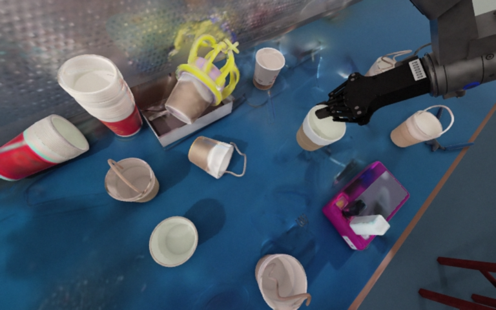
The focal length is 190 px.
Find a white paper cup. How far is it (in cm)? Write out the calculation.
Location: (267, 70)
Endpoints: (255, 67), (280, 70)
Span in pixels = sqrt((280 - 255)**2 + (70 - 67)**2) = 25 px
Physical span ~ 5.8 cm
Distance from the camera = focal length * physical span / span in pixels = 190 * 5.8 / 25 = 44.1 cm
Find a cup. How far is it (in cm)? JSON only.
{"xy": [194, 81], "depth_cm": 32.4}
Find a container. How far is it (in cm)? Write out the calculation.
Location: (413, 127)
Endpoints: (416, 111), (427, 140)
Span in pixels = sqrt((427 - 416)**2 + (140 - 111)**2) = 31 px
Physical span ~ 7.1 cm
Distance from the camera = focal length * physical span / span in pixels = 190 * 7.1 / 31 = 43.5 cm
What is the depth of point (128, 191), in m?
0.34
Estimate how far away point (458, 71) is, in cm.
21.6
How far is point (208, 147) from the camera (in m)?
0.34
